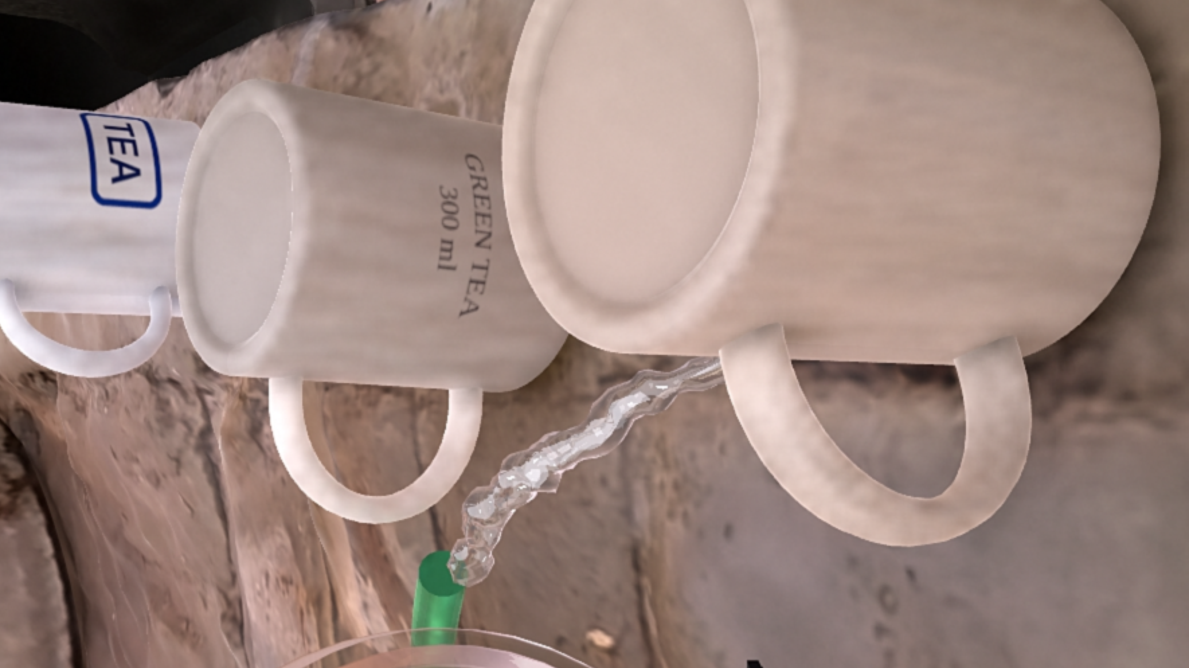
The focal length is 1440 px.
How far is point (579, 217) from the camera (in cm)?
26.6
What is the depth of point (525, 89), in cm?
27.9
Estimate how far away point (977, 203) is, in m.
0.245
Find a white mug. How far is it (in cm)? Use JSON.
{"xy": [848, 167], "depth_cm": 22.7}
